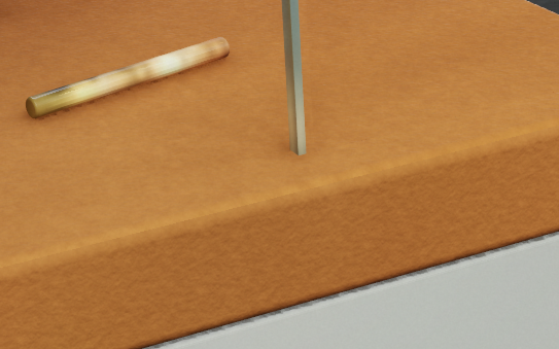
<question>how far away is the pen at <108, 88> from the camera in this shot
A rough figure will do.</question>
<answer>0.56 meters</answer>
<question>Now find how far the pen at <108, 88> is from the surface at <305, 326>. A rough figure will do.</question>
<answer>0.12 meters</answer>
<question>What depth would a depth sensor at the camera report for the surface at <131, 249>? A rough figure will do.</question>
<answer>0.46 meters</answer>
